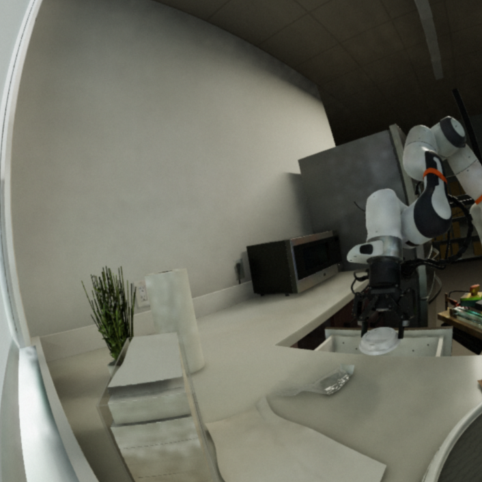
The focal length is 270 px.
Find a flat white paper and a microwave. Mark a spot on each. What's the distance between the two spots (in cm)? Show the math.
Flat white paper: pixel (268, 470), depth ≈ 26.8 cm
Microwave: pixel (315, 265), depth ≈ 145.7 cm
Gap across the image ≈ 47.9 cm
Depth gap = 145.7 - 26.8 = 118.9 cm
Straight-line distance = √(gap across the image² + depth gap²) = √(47.9² + 118.9²) = 128.2 cm
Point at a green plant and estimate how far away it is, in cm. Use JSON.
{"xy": [112, 331], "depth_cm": 57.3}
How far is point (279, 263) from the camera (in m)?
1.384
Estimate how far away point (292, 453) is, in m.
0.293
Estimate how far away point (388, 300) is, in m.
0.485
